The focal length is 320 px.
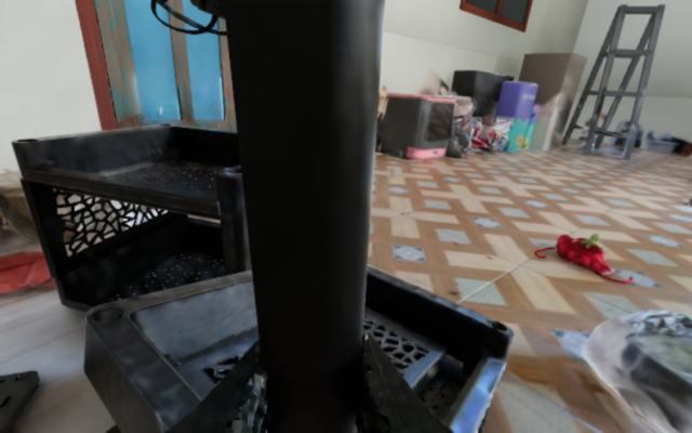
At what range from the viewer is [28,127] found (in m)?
1.150

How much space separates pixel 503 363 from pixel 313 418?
382mm

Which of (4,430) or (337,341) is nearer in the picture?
(337,341)

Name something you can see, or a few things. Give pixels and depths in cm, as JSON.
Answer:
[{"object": "black patterned plastic panel", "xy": [425, 369], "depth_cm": 36.4}, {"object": "red strawberry toy", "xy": [589, 249], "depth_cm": 82.8}, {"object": "large black crate", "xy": [90, 168], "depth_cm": 53.4}]

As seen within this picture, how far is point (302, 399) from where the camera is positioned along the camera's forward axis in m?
0.079

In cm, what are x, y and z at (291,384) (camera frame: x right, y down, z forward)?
(-1.3, 4.0, 7.6)

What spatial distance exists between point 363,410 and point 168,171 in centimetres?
65.2

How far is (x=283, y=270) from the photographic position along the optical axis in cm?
6.3

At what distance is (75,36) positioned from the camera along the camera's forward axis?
1148 mm

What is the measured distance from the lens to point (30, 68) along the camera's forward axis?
110.7 centimetres

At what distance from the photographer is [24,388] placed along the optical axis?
0.399m

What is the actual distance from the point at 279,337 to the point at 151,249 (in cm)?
73.7

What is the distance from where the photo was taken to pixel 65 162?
19.50 inches

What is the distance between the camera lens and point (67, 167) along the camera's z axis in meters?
0.499

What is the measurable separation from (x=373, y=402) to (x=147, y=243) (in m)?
0.744

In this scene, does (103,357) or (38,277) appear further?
(38,277)

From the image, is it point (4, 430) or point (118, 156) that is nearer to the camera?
point (4, 430)

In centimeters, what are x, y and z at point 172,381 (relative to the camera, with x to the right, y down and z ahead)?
(-11.8, 11.3, 22.1)
